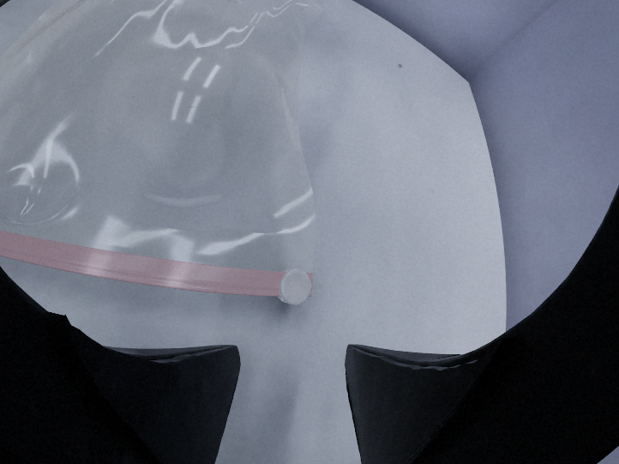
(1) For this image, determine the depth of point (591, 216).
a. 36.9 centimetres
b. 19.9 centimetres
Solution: b.
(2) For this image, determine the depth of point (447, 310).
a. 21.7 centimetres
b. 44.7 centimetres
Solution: a.
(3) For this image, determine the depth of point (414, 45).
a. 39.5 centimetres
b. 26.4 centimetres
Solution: a.
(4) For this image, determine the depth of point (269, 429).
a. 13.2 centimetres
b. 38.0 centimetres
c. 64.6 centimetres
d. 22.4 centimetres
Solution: a.
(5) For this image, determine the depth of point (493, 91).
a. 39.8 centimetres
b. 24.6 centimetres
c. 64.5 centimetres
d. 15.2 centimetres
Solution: a.
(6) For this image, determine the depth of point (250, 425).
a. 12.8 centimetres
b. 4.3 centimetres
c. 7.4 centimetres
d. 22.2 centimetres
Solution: a.
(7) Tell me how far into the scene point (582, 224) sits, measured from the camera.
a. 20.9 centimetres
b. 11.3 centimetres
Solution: a.
